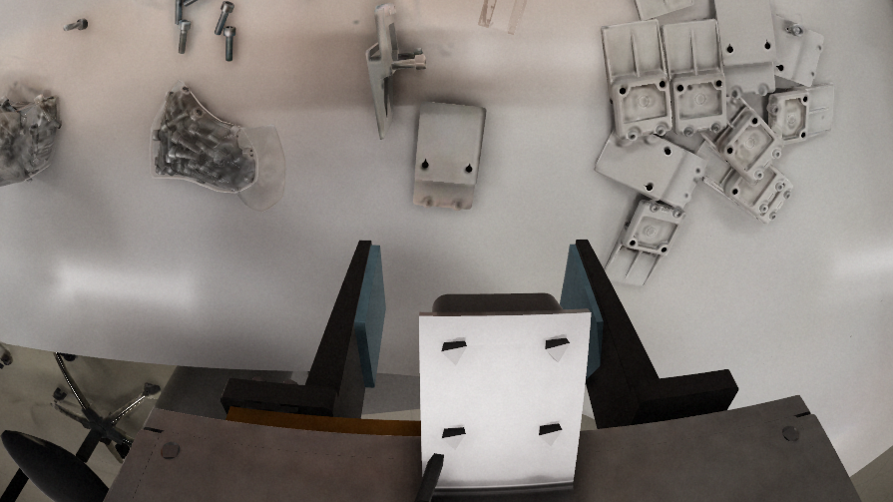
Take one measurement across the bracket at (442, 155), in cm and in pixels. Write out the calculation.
Physical size ≈ 4.6 cm
Edge pixels: (416, 153), (479, 160)
Apparent size = √((479 - 416)² + (160 - 153)²) = 63 px
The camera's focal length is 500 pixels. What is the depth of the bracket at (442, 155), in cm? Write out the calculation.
Distance = focal length · physical size / apparent size = 500 · 4.6 / 63 = 36.5 cm
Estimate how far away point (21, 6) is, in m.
0.316
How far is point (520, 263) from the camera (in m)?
0.414
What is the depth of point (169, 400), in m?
0.482
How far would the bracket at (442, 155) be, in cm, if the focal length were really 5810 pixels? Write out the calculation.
Distance = focal length · physical size / apparent size = 5810 · 4.6 / 63 = 424.2 cm
